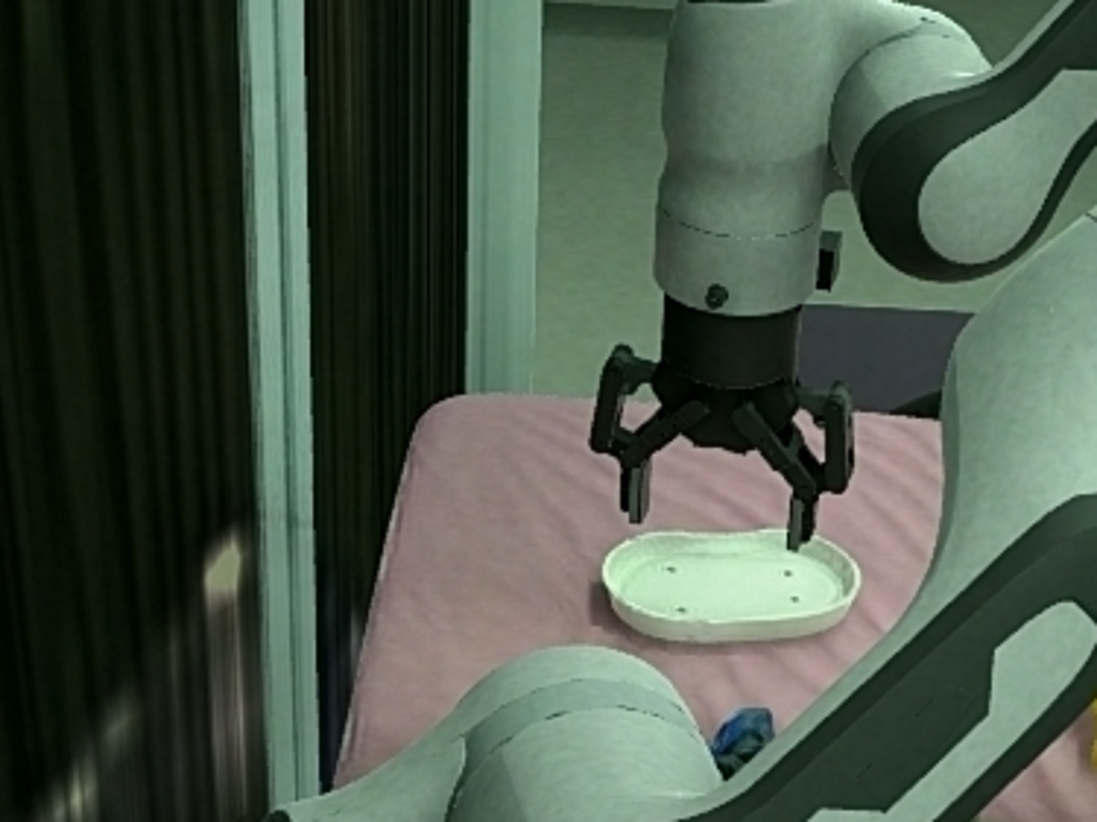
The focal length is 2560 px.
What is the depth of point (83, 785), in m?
2.010
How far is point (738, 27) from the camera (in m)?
1.267
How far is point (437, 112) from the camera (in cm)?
238.3
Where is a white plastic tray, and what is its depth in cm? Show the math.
Location: (656, 604)
Endpoints: (608, 589), (859, 583)
Span in pixels = sqrt((859 - 608)**2 + (589 - 583)**2) = 251 px
Physical span ~ 16.4 cm
Distance = focal length * physical span / span in pixels = 2560 * 16.4 / 251 = 167.3 cm
